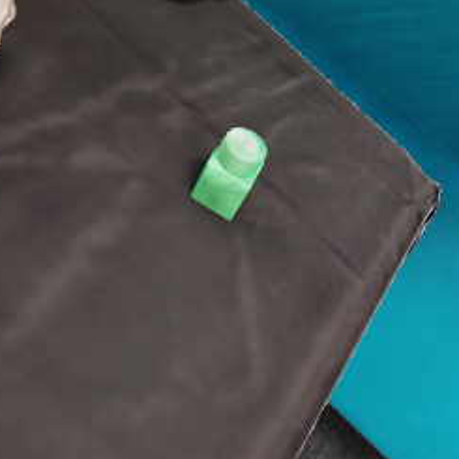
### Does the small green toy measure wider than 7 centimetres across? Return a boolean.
False

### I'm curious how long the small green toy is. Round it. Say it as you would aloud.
Six centimetres.

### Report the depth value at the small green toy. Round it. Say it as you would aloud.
Twenty-four centimetres.

